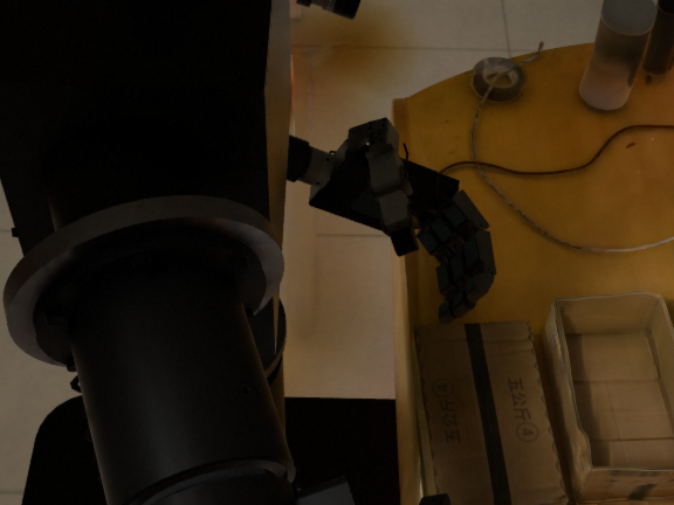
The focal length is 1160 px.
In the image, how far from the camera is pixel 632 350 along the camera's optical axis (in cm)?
136.2

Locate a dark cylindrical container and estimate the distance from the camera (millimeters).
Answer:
[664,25], 1589 millimeters

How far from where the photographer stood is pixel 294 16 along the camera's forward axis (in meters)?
2.881

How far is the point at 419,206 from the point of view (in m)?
1.359

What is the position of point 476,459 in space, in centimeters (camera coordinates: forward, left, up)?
(118.3, -14.3, -21.3)

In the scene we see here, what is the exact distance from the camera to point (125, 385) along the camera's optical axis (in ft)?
2.039

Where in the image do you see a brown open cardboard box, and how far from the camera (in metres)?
(627,406), 1.318 metres

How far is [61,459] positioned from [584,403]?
0.768 metres

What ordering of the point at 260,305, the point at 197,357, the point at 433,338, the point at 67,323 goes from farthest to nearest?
the point at 433,338
the point at 260,305
the point at 67,323
the point at 197,357

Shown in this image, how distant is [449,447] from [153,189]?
0.599 m

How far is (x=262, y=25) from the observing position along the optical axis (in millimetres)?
716

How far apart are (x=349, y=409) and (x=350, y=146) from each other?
1.802ft

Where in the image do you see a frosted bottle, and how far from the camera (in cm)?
(613, 56), 155.2 cm

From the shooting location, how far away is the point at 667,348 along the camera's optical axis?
131.8cm

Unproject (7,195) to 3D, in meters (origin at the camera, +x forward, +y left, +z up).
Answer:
(0.755, 0.212, 0.037)

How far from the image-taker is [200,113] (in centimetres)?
69.4

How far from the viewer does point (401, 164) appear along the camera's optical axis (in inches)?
50.58

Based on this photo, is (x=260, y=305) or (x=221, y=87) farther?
(x=260, y=305)

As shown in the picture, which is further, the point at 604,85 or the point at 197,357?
the point at 604,85

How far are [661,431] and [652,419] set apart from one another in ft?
0.060
